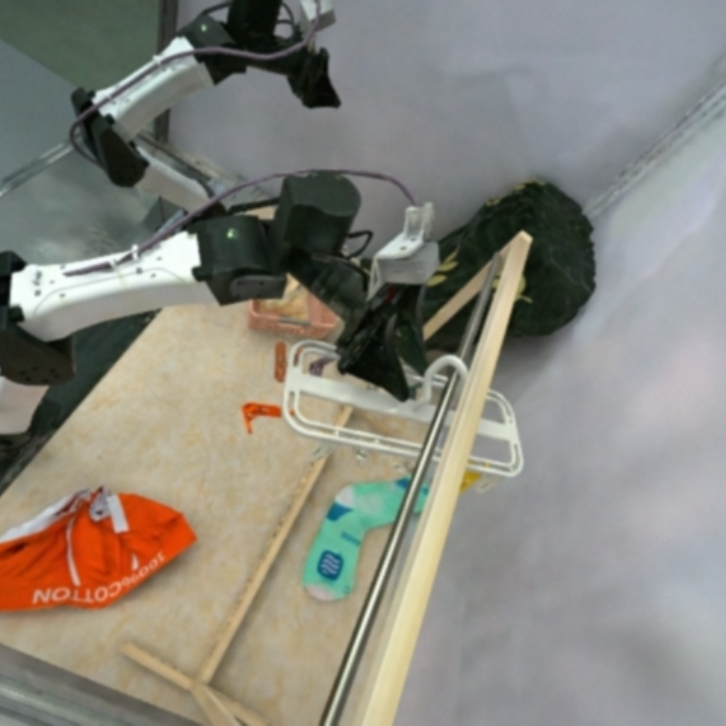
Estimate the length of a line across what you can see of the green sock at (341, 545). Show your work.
Actual size ≈ 27.3 cm
Endpoints: (311, 595), (381, 482)
Apparent size = √((381 - 311)² + (595 - 482)²) = 133 px
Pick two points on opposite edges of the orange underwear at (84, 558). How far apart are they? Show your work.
Actual size ≈ 18.2 cm
Endpoints: (54, 504), (110, 603)
Apparent size = √((110 - 54)² + (603 - 504)²) = 114 px
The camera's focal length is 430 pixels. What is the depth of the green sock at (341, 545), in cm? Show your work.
Depth = focal length × actual size / apparent size = 430 × 27.3 / 133 = 88.3 cm
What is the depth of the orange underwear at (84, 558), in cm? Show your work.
Depth = focal length × actual size / apparent size = 430 × 18.2 / 114 = 68.6 cm
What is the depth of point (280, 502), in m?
0.877
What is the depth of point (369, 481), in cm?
98.3
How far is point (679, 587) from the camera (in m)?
0.450
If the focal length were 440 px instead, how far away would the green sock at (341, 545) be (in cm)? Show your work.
Depth = focal length × actual size / apparent size = 440 × 27.3 / 133 = 90.3 cm
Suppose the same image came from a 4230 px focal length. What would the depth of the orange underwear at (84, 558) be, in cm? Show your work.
Depth = focal length × actual size / apparent size = 4230 × 18.2 / 114 = 675.3 cm
